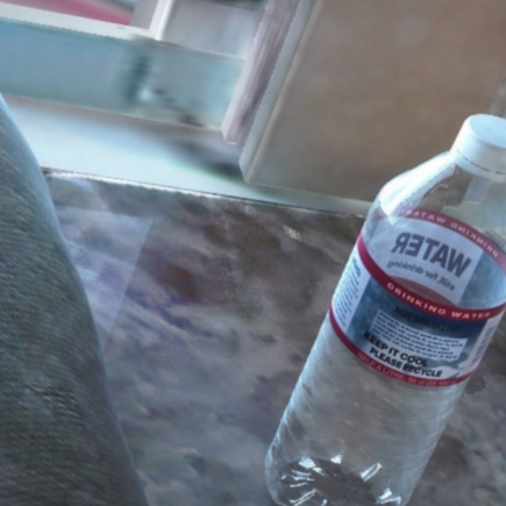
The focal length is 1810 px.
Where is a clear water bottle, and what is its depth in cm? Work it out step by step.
Position in the image: (458, 237)
Edge pixels: (325, 316), (467, 382)
Size in the image = sqrt((467 - 325)^2 + (382 - 316)^2) = 157 px
Real size ≈ 6.2 cm
Distance from the camera = focal length * real size / size in the image = 1810 * 6.2 / 157 = 71.5 cm
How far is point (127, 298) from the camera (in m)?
0.84
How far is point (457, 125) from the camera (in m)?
1.06
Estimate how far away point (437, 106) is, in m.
1.04
